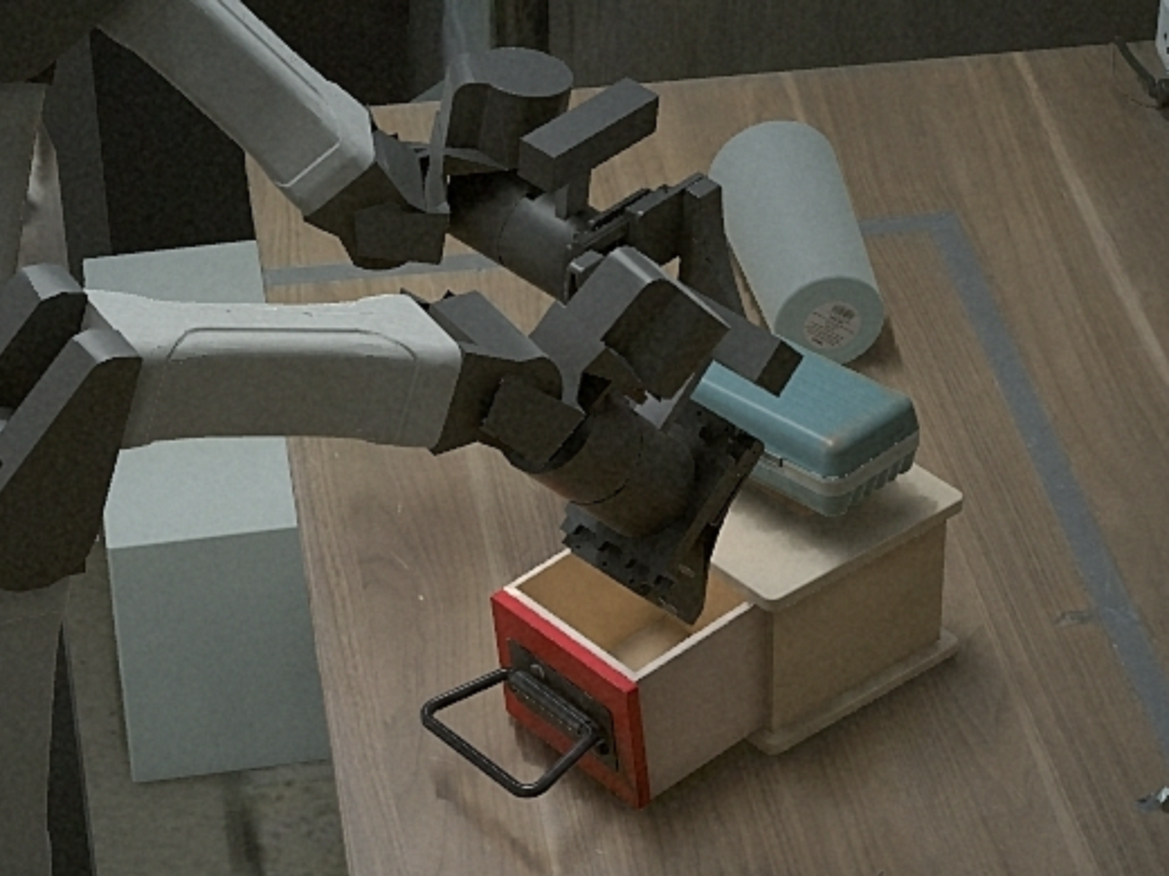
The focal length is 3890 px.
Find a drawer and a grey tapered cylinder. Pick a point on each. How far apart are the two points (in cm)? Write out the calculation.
Drawer: at (630, 710), depth ~ 211.2 cm
Grey tapered cylinder: at (769, 207), depth ~ 252.4 cm
Gap across the image ~ 32.8 cm
Depth gap = 252.4 - 211.2 = 41.2 cm
Total distance = sqrt(gap across the image**2 + depth gap**2) = sqrt(32.8**2 + 41.2**2) = 52.7 cm
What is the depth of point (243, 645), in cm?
347.4
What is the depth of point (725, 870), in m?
2.12
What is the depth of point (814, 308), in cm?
247.5
